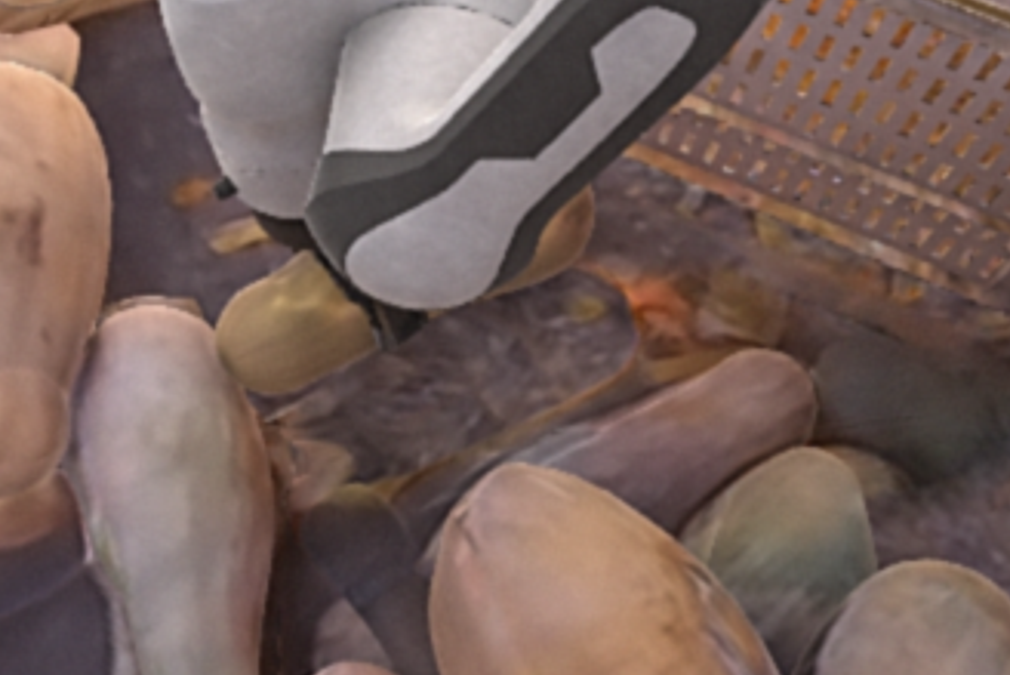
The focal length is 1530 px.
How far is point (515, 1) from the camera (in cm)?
67.5
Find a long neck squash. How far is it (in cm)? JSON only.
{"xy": [140, 383], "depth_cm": 90.3}
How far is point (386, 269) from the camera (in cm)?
64.5
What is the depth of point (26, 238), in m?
0.90
